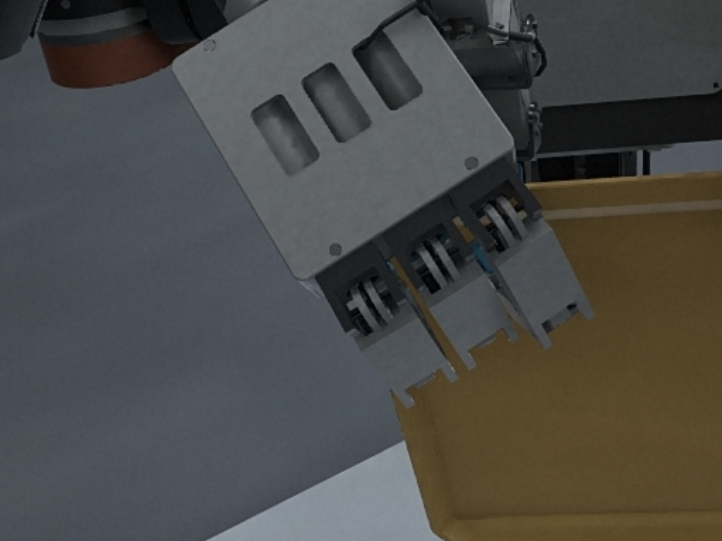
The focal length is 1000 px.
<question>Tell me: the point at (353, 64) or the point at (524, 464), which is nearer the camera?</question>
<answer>point at (353, 64)</answer>
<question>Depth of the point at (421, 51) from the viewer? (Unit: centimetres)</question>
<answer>39.7</answer>
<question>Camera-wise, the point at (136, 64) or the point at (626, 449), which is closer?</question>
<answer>point at (626, 449)</answer>
